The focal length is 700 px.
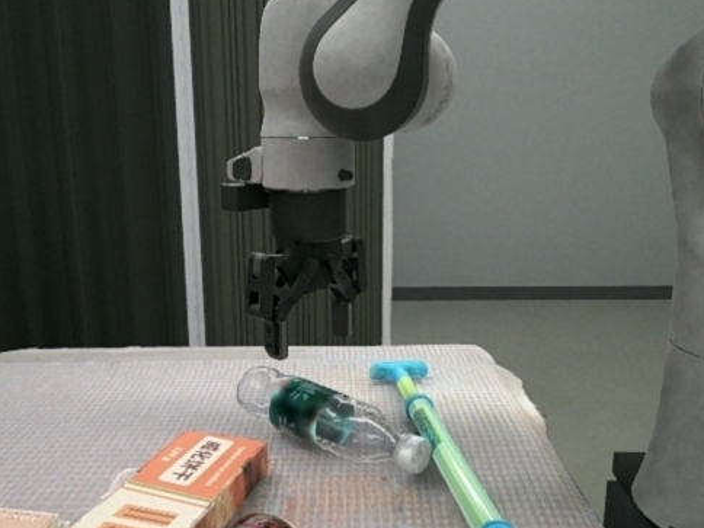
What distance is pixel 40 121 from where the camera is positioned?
138.4 cm

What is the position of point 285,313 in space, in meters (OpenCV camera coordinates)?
(-0.062, 0.046, 0.656)

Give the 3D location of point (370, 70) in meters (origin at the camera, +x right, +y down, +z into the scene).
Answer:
(0.013, -0.138, 0.501)

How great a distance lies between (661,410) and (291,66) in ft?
1.38

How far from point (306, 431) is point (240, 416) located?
0.12 meters

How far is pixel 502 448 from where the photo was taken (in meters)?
0.70

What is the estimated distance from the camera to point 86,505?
0.60 meters

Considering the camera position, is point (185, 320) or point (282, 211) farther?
point (185, 320)

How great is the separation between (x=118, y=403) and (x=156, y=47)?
0.90m

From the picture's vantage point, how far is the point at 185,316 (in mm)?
1585

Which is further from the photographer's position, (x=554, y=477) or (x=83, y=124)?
(x=83, y=124)

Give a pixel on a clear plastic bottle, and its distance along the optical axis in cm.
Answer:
(344, 425), 65.7 cm

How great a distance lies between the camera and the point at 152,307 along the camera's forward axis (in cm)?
154.7

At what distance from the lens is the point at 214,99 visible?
1524mm

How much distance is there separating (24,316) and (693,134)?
1313mm

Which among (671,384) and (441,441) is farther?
(441,441)

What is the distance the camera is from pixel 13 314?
1.43 metres

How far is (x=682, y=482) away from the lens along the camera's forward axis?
1.754ft
